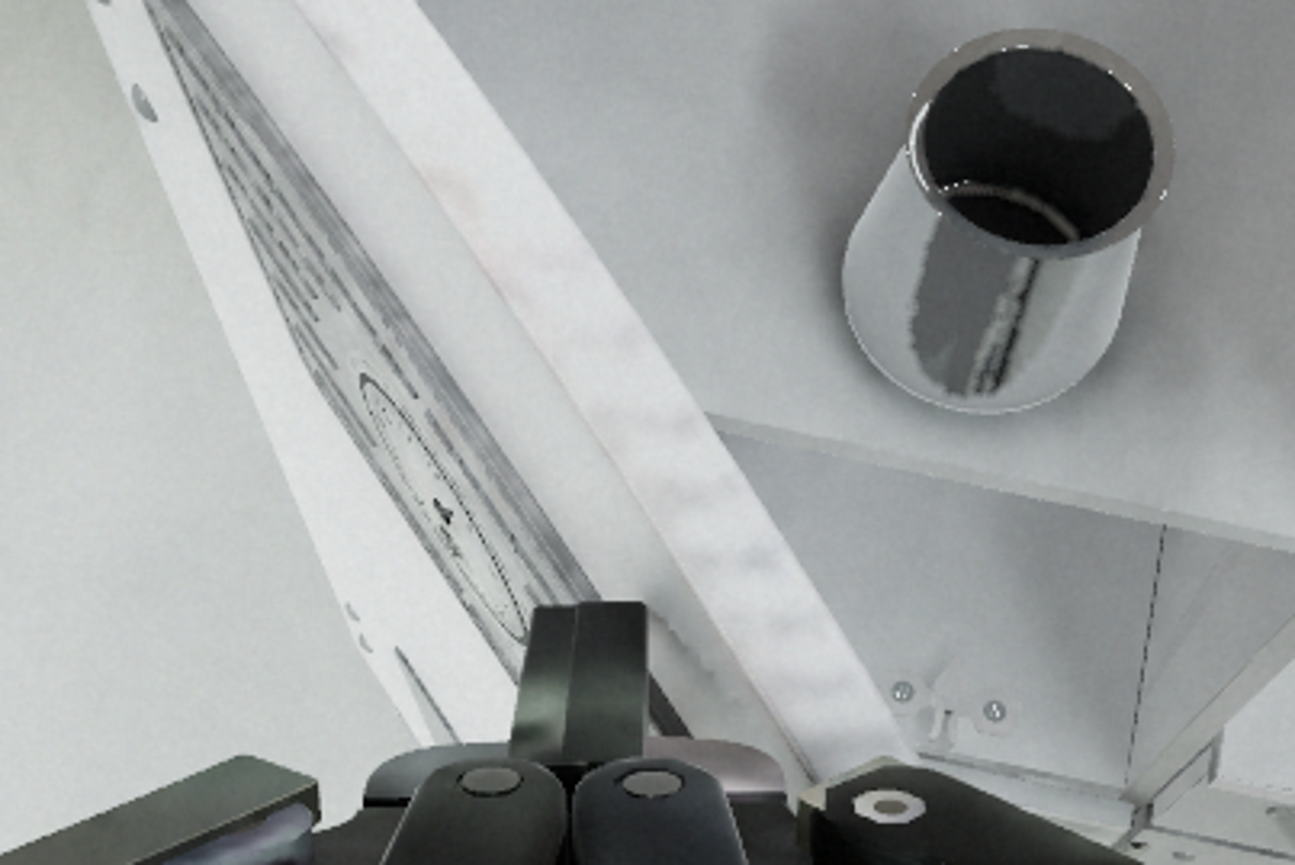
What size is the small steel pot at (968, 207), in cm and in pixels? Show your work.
Actual size ~ 8.4 cm
Edge pixels: (938, 404), (1075, 36)
Size in the image = sqrt((1075 - 938)**2 + (404 - 36)**2) = 393 px
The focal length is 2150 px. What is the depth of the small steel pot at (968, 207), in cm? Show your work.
Distance from the camera = focal length * actual size / size in the image = 2150 * 8.4 / 393 = 46.0 cm
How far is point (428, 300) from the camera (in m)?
0.22
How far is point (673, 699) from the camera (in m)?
0.23
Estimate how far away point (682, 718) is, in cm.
22.7
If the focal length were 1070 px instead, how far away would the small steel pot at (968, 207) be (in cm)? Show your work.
Distance from the camera = focal length * actual size / size in the image = 1070 * 8.4 / 393 = 22.9 cm
